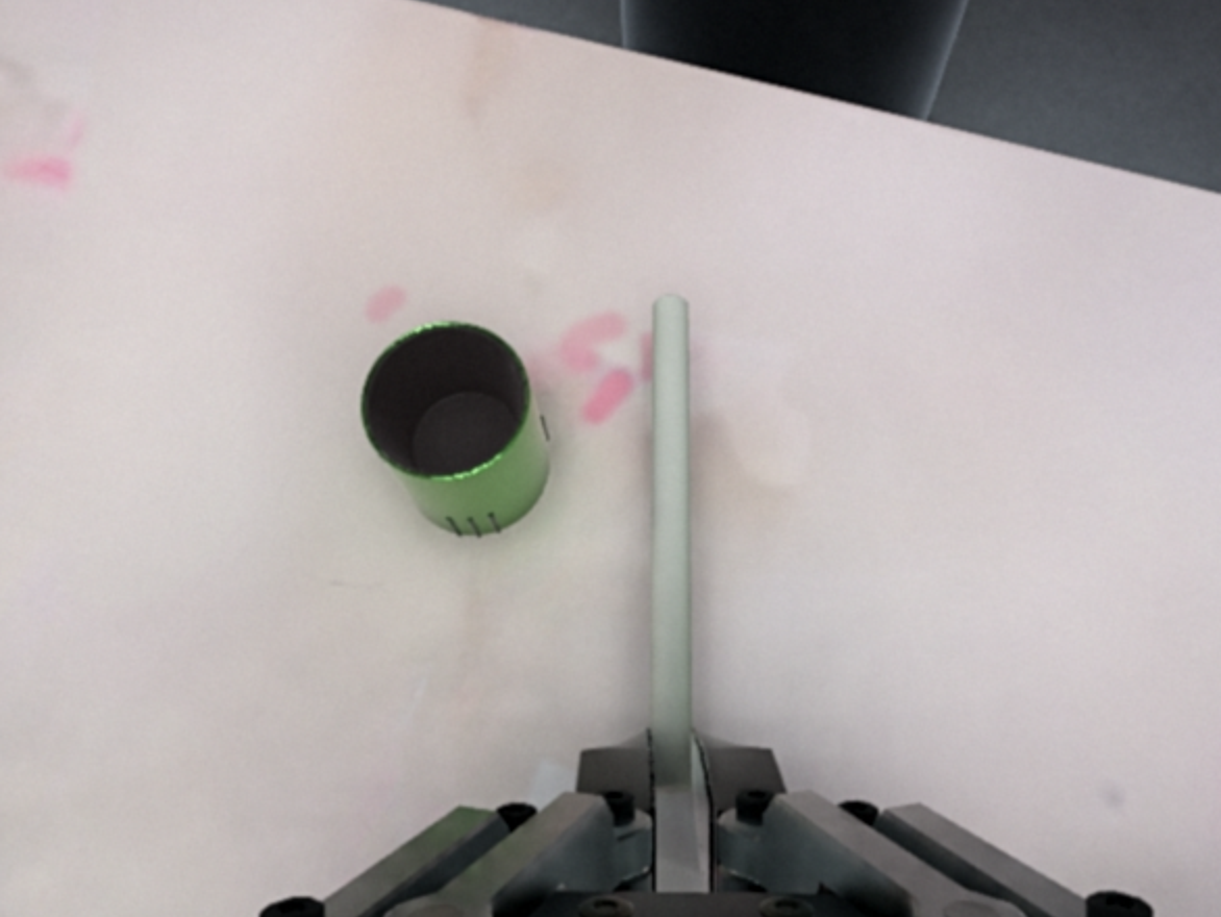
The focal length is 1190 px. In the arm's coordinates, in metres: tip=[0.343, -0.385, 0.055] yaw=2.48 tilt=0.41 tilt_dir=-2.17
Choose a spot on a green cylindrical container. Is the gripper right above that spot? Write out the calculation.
Green cylindrical container: at (434, 401)
Where the gripper would land: (670, 755)
Error right in the image ≈ -0.053 m
Error up in the image ≈ 0.078 m
Image right, in the arm's axes = (cos(yaw), sin(yaw)) = (cos(2.48), sin(2.48)) = (-0.789, 0.614)
Image up, in the arm's axes = (-sin(yaw), cos(yaw)) = (-0.614, -0.789)
Move = error right × image right + error up × image up = -0.053 × (-0.789, 0.614) + 0.078 × (-0.614, -0.789) = (-0.006, -0.094) m
Target = tip + move = (0.343, -0.385) + (-0.006, -0.094) = (0.337, -0.479) m
Distance to move = √((-0.006)² + (-0.094)²) = 0.094 m
Lined up (within 0.02 m)? 0.094 ≥ 0.02, so no
